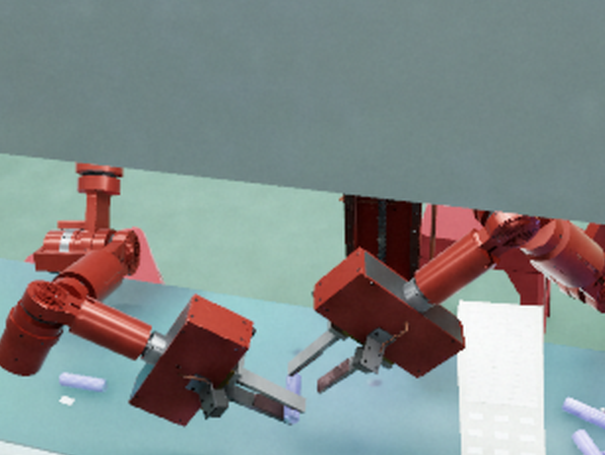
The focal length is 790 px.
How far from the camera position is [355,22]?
0.558 metres

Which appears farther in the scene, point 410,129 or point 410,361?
point 410,361

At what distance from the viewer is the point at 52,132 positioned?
704mm

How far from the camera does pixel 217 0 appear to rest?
579mm

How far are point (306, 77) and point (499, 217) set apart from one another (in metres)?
0.279

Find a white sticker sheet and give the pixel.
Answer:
[501, 357]

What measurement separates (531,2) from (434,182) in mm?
155

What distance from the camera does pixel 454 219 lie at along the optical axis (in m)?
1.782

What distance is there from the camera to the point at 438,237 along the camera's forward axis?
5.717 ft

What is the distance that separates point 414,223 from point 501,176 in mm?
825

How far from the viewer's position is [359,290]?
819 mm

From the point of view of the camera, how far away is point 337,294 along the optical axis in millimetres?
824

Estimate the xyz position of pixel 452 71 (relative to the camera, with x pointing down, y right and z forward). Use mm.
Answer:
(-108, 104, 559)

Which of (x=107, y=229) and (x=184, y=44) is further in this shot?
(x=107, y=229)

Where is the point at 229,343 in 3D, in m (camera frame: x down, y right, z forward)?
(0.123, -0.077, 0.829)

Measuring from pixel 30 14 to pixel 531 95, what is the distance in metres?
0.387

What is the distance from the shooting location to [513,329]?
1119 millimetres

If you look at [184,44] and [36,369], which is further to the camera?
[36,369]
